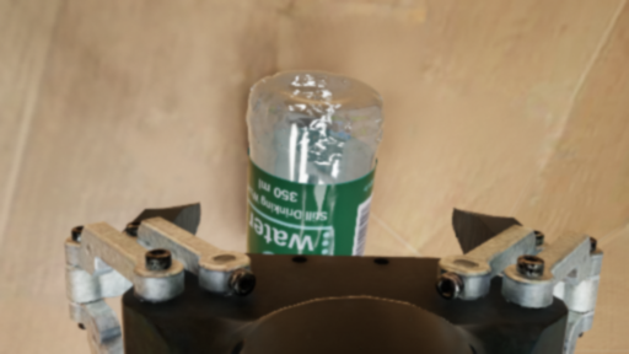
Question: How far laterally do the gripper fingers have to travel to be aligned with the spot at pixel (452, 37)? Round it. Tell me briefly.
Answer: About 6 cm to the right.

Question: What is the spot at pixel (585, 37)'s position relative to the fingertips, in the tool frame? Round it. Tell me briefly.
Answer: 15 cm to the right, 7 cm up and 10 cm forward.

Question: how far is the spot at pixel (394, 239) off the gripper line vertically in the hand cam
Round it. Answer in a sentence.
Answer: Nudge it 5 cm down.

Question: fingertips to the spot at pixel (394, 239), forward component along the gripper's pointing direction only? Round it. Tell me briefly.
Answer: 9 cm in the pointing direction.

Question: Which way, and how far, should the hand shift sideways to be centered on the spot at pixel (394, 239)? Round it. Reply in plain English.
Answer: 4 cm to the right to line up with the spot at pixel (394, 239).

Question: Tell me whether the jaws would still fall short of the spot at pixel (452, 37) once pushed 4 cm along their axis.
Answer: Yes.

